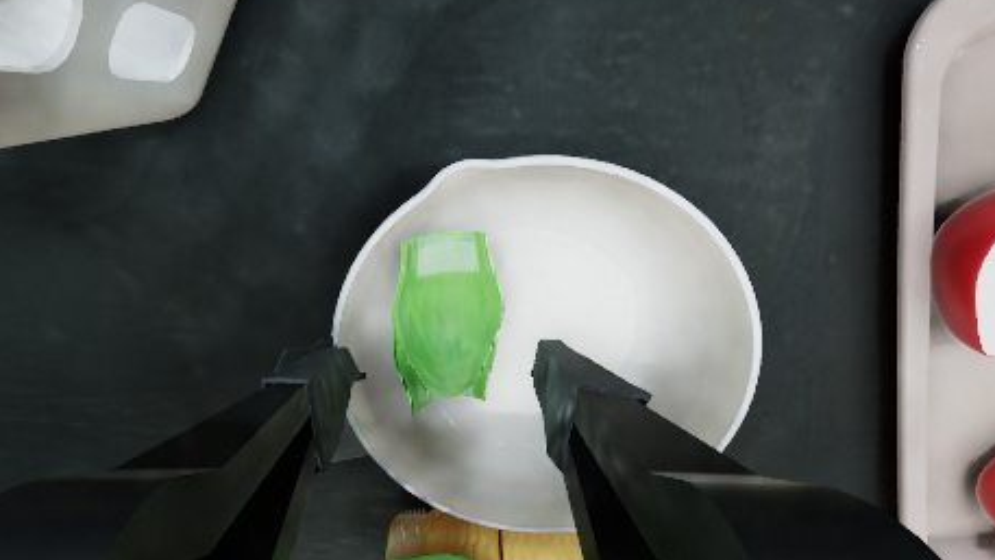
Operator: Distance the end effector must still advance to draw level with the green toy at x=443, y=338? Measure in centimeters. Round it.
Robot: 2
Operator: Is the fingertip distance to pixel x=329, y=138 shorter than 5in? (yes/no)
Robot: yes
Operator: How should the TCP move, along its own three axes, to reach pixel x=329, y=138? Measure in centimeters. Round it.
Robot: 4 to the left, then 6 up, then 3 forward
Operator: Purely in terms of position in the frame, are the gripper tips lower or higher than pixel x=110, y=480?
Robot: higher
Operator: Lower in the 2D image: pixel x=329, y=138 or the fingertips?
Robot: the fingertips
